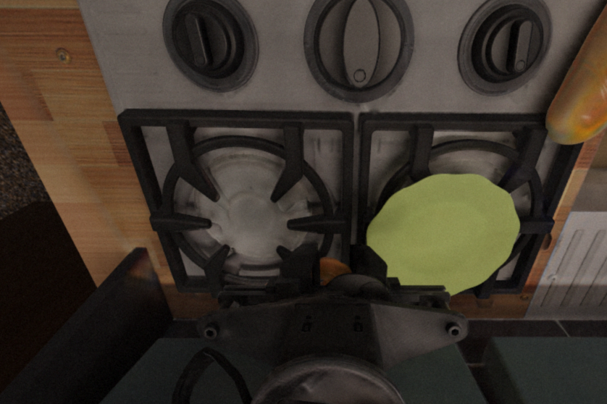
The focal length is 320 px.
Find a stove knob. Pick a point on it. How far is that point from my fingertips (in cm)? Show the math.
Where the fingertips would meet: pixel (336, 263), depth ≈ 17.9 cm
Stove knob: pixel (193, 25), depth ≈ 14.9 cm
Forward = object depth - fingertip depth = 14.9 - 17.9 = -3.0 cm
Right of the fingertips ≈ -6.6 cm
Down from the fingertips ≈ -11.4 cm
Total distance = √(forward² + right² + down²) = √((-3.0)² + (-6.6)² + (-11.4)²) = 13.5 cm
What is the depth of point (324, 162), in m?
0.21
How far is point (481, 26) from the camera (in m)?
0.17
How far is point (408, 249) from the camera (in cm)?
21.6
